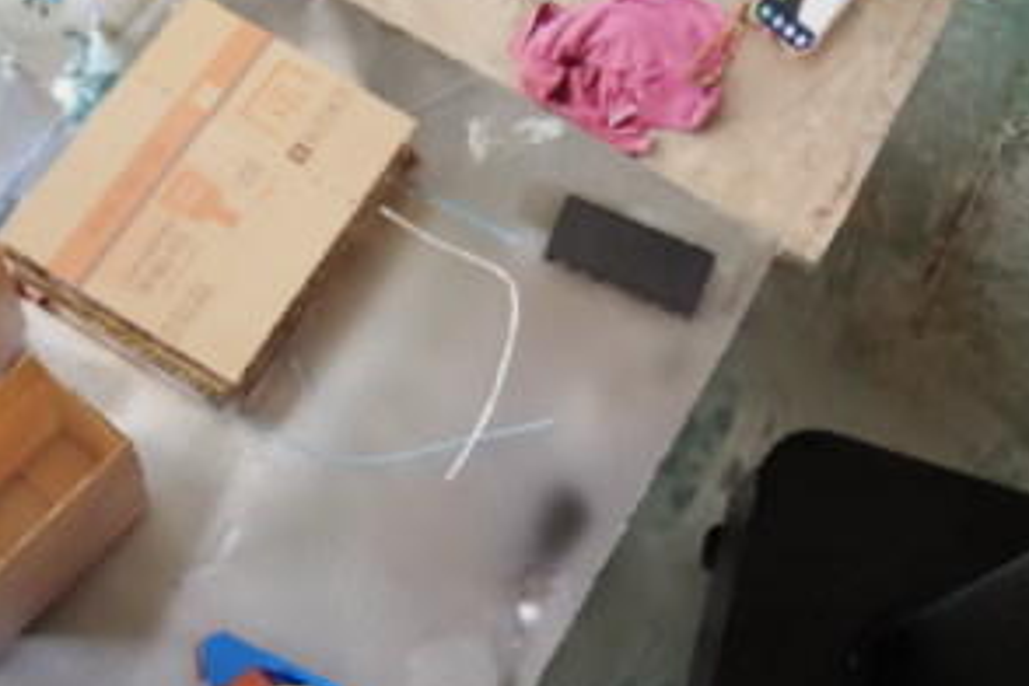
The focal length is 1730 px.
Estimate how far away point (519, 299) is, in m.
1.685
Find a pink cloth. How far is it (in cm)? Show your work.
Pixel: (614, 68)
Edge pixels: (522, 71), (713, 71)
Apparent size = 713 - 522 = 191 px
True size ≈ 20.6 cm
Distance = focal length * true size / apparent size = 1730 * 20.6 / 191 = 186.6 cm
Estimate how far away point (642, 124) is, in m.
1.812
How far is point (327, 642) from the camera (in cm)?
153.0
